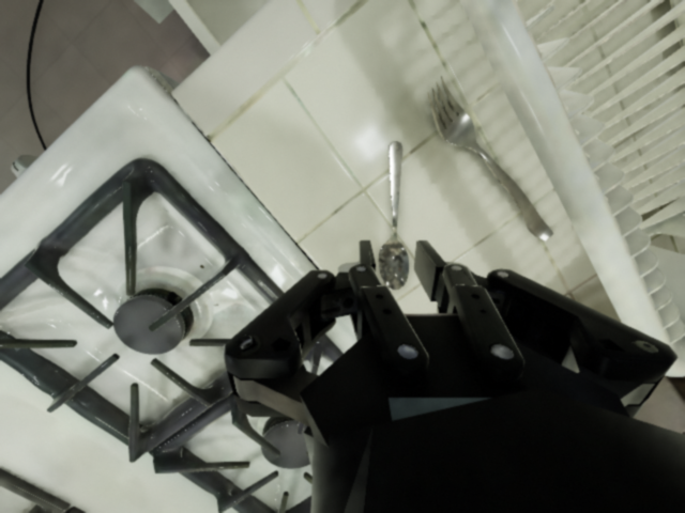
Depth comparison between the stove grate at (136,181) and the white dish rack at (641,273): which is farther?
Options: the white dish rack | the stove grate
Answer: the stove grate
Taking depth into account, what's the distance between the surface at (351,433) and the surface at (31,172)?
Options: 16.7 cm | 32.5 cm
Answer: 32.5 cm
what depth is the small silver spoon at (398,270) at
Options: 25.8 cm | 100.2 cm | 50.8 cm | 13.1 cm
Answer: 25.8 cm
